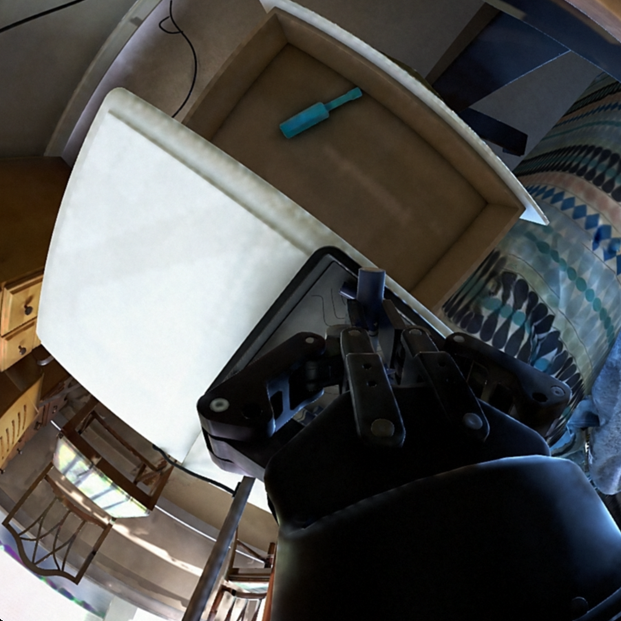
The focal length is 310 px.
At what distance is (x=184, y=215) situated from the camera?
234 mm

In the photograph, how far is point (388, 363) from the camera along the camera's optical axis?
0.143 meters

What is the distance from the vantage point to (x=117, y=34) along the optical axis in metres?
0.615

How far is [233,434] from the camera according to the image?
80 mm

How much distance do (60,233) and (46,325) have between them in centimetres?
14.2

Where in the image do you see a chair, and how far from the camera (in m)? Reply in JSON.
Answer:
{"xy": [83, 463], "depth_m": 0.862}

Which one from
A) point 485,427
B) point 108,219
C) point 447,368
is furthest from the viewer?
point 108,219

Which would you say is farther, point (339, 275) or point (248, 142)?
point (248, 142)

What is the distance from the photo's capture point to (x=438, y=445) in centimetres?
7.2

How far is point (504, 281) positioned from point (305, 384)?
33.3cm

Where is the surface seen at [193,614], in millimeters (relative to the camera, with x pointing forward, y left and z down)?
(154, 98, 254)

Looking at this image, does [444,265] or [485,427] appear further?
[444,265]

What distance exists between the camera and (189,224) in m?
0.236

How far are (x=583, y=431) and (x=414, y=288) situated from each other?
1.254 ft

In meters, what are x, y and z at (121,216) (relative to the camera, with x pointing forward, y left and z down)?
(0.239, 0.176, -0.085)

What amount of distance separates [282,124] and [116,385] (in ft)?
1.258

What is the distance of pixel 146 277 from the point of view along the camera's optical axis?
0.852 feet

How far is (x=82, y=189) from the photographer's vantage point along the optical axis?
0.764ft
